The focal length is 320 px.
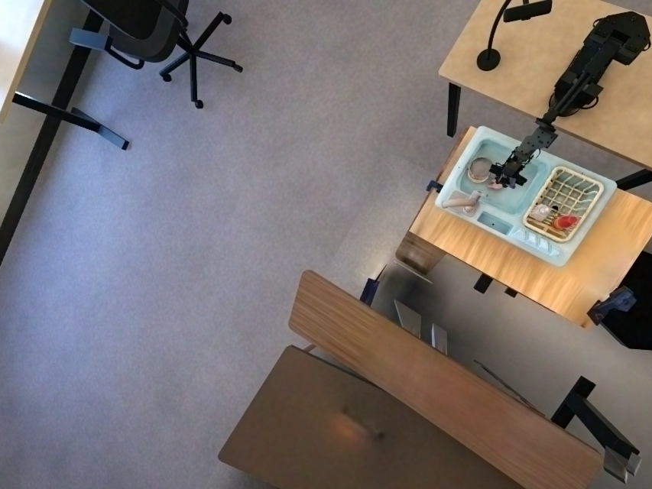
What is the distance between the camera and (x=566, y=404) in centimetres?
145.5

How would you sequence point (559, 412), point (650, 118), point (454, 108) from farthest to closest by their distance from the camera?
1. point (559, 412)
2. point (454, 108)
3. point (650, 118)

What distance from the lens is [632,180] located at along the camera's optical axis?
107.0cm

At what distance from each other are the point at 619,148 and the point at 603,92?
0.179 metres

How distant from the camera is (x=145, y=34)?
1.656 metres

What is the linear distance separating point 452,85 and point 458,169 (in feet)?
1.492

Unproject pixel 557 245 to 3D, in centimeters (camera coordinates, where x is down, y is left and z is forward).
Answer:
(0.1, -64.5, 85.6)

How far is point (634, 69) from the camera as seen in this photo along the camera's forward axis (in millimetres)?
896

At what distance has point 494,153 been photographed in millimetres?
970

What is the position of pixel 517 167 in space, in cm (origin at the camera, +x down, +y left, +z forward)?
(-19.7, -49.3, 79.5)

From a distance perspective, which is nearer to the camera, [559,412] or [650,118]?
[650,118]

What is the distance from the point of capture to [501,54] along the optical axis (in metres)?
1.023

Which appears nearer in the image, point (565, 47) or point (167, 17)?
point (565, 47)

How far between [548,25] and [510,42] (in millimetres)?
114

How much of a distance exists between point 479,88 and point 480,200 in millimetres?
397

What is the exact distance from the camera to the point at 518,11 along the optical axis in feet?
2.255

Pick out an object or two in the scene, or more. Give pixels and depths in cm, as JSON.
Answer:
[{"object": "yellow dish rack", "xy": [549, 233], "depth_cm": 89.3}, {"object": "blue clamp", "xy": [622, 296], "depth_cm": 81.0}]

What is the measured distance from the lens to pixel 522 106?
996 mm
